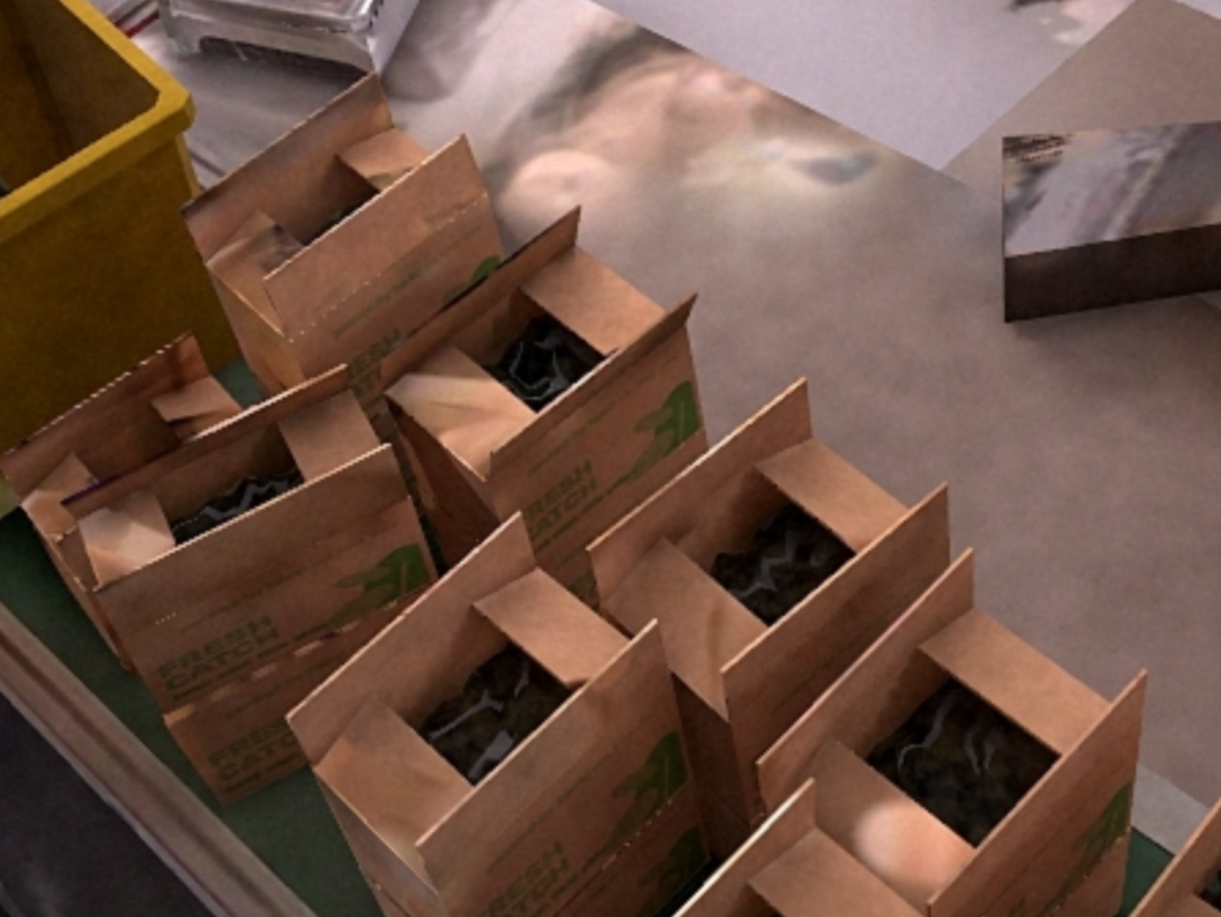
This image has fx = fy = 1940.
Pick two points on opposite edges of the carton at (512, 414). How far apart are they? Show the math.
True size ≈ 21.0 cm
Endpoints: (424, 487), (653, 301)
Size in the image = √((653 − 424)² + (487 − 301)²) = 295 px
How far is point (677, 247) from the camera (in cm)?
169.9
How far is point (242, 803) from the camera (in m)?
1.38
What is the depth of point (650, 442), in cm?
133.7
